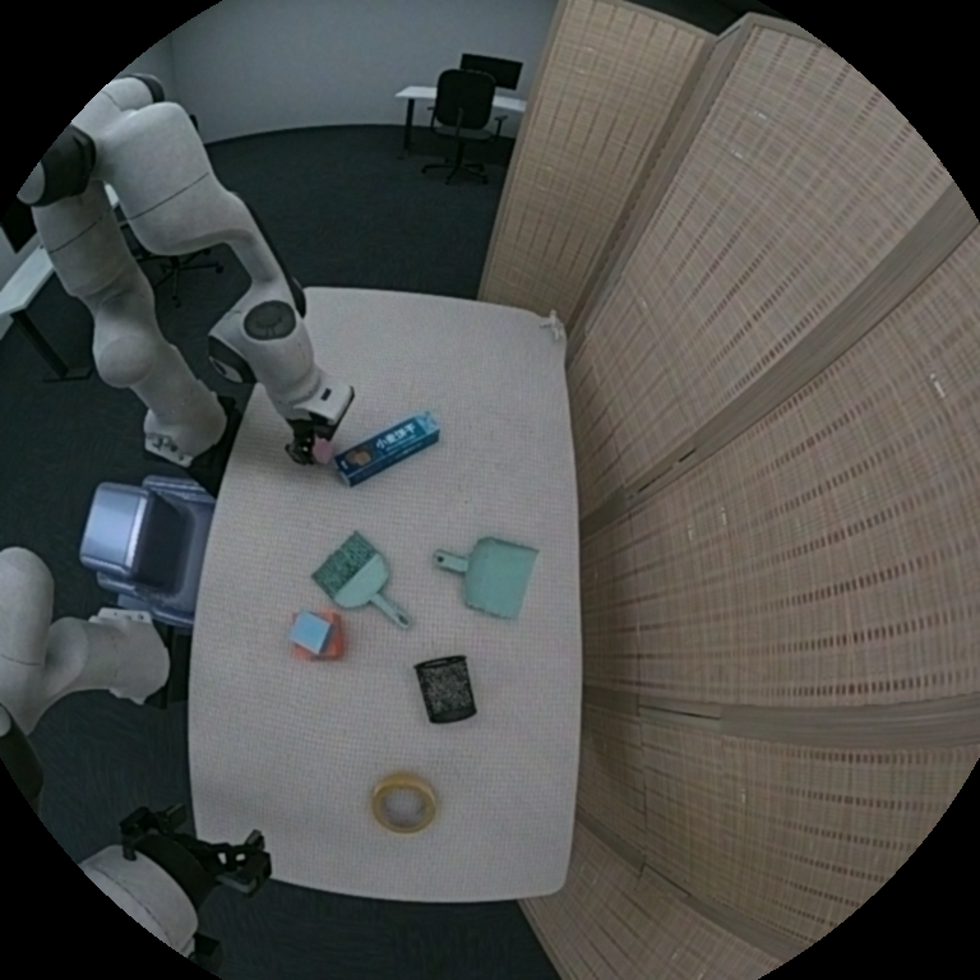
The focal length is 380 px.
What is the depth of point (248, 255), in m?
0.381
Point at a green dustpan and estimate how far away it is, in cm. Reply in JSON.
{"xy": [491, 563], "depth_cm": 70.3}
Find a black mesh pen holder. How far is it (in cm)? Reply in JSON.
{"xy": [437, 719], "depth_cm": 51.8}
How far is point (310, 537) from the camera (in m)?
0.655
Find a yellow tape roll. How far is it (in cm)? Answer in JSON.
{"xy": [417, 785], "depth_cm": 48.7}
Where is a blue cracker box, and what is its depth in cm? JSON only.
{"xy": [379, 447], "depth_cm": 70.6}
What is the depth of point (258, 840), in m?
0.216
